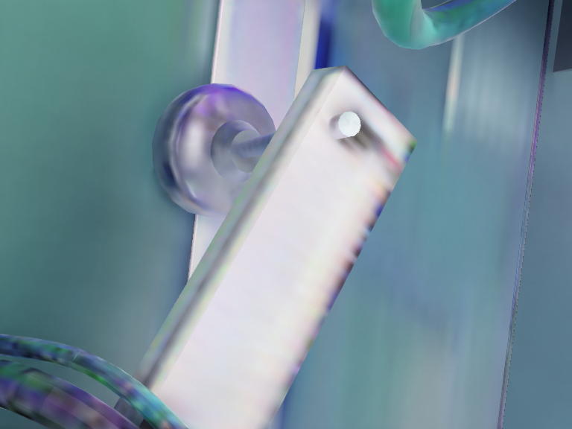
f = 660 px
What is the distance between the camera and the cables seen at (x=63, y=351)? Answer in mm. Use a full sentence.
The distance from the camera to the cables seen at (x=63, y=351) comes out to 151 mm.
What is the depth value of the spot at (x=275, y=357)? Answer in mm. Use a full sentence.
The z-distance from the camera to the spot at (x=275, y=357) is 167 mm.
What's the distance to the spot at (x=226, y=424) from the camera position? Answer in mm. Use a full sentence.
The z-distance from the camera to the spot at (x=226, y=424) is 161 mm.
Compare the spot at (x=272, y=199) with the spot at (x=233, y=135): which one is closer to the camera? Use a full sentence.
In the depth comparison of the spot at (x=272, y=199) and the spot at (x=233, y=135), the closer one is the spot at (x=272, y=199).
